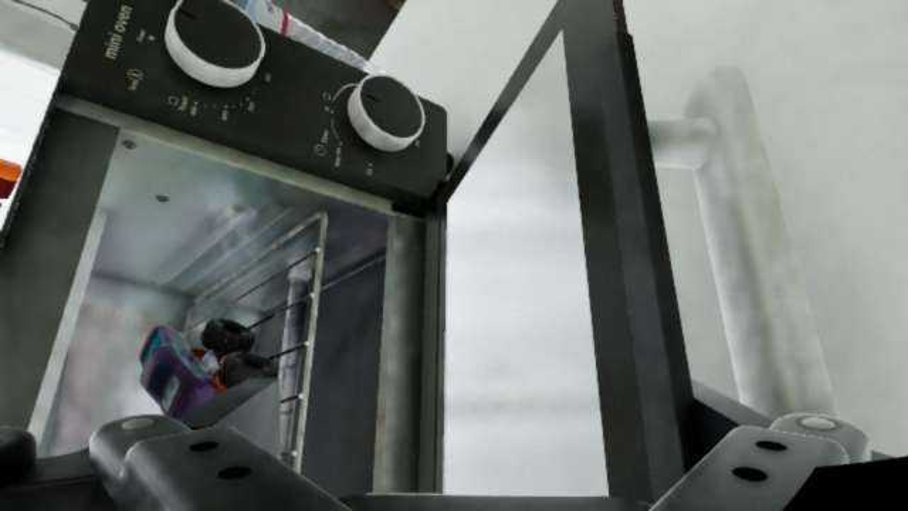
the surface at (118, 371) along-axis offset from the fingertips = 25.7 centimetres
tool tip to the surface at (285, 408) along axis = 20.0 centimetres
the oven wire rack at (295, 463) vertical offset from gripper line, gripper frame = 5.1 centimetres down
L/R of the oven wire rack w.r.t. gripper = Left
the surface at (118, 371) horizontal side vs hand = Left
approach-axis distance from the jaw tips to the oven wire rack = 9.7 centimetres
lateral gap from the jaws to the surface at (285, 408) = 10.5 centimetres to the left
